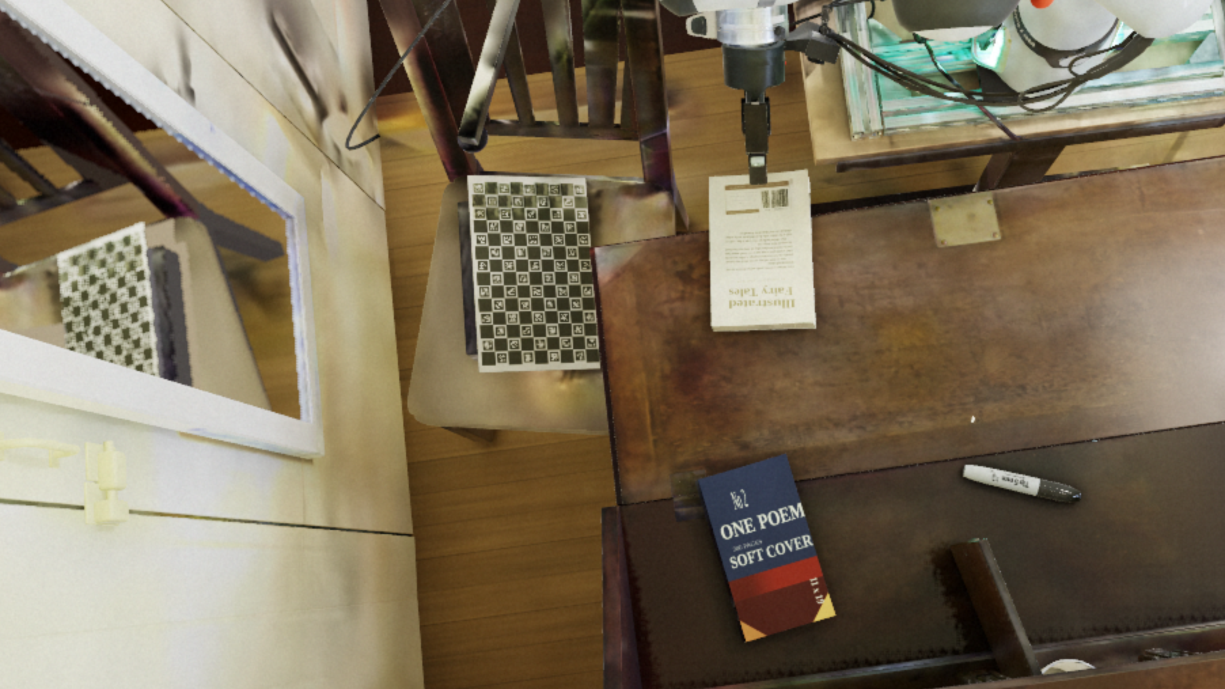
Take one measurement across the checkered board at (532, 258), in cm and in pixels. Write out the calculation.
Real size ≈ 29.0 cm
Edge pixels: (527, 176), (539, 370)
Size in the image = √((539 - 527)² + (370 - 176)²) = 194 px
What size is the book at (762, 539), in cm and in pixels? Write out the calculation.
Real size ≈ 19.0 cm
Edge pixels: (741, 467), (789, 629)
Size in the image = √((789 - 741)² + (629 - 467)²) = 169 px
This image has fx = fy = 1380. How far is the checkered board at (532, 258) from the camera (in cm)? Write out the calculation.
Distance = focal length · real size / size in the image = 1380 · 29.0 / 194 = 206.3 cm
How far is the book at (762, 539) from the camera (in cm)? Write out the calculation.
Distance = focal length · real size / size in the image = 1380 · 19.0 / 169 = 155.1 cm
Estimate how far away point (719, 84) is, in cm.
259.4
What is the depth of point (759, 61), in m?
1.630
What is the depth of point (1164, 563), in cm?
158.7
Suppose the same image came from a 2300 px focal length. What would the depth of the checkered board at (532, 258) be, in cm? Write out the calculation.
Distance = focal length · real size / size in the image = 2300 · 29.0 / 194 = 343.8 cm
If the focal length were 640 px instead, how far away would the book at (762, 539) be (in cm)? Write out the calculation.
Distance = focal length · real size / size in the image = 640 · 19.0 / 169 = 72.0 cm
